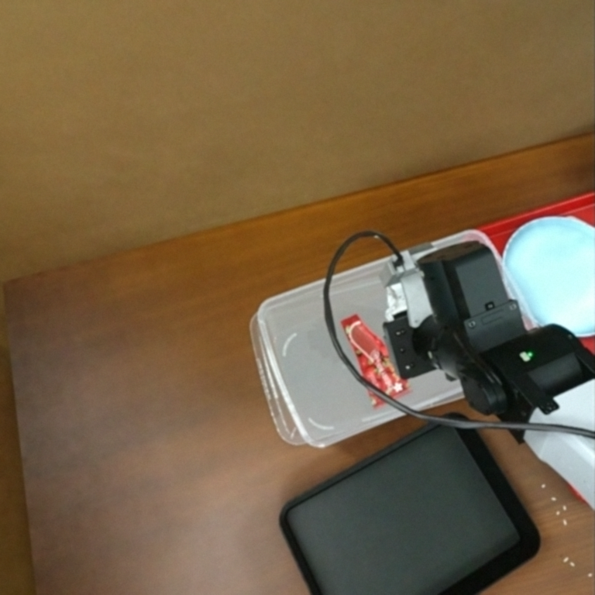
How do the spot at pixel (301,21) and the spot at pixel (441,531) compare, which is closer to the camera? the spot at pixel (301,21)
Camera-to-spot at pixel (201,91) range in millimetres? 539 millimeters
I need to know which of the spot at pixel (62,329) and the spot at pixel (529,175) is farther from the camera. the spot at pixel (529,175)
